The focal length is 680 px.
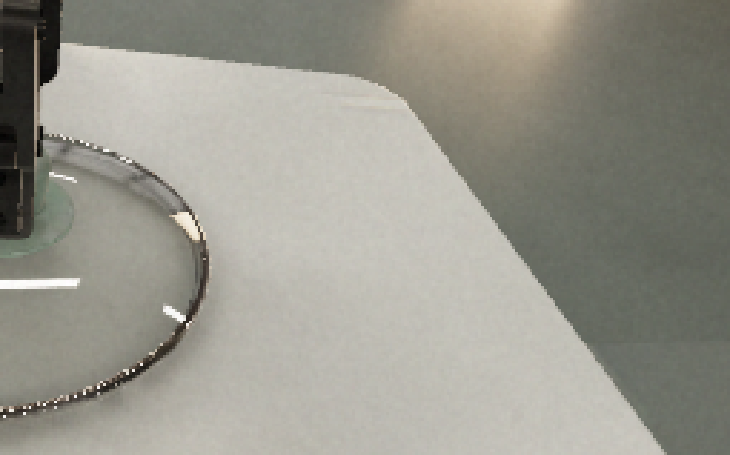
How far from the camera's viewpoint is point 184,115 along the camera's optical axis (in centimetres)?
37.2

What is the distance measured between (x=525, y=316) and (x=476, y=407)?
0.225 feet

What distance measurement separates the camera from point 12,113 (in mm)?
155

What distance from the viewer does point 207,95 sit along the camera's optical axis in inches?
15.67

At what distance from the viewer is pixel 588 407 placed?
291 mm

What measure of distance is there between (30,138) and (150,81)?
239 millimetres

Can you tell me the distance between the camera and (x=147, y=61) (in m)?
0.410

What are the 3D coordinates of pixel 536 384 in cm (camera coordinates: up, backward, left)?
(-6.3, -29.1, -6.7)

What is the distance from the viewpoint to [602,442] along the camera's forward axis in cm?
27.8

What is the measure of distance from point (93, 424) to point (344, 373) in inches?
3.72

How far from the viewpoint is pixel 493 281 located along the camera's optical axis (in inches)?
13.33

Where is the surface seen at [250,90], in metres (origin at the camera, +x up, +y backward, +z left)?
(0.087, -0.420, 0.074)

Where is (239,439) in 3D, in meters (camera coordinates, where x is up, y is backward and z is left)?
(-0.070, -0.223, 0.043)

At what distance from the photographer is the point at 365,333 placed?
28.2 cm

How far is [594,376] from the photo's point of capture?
30.7cm
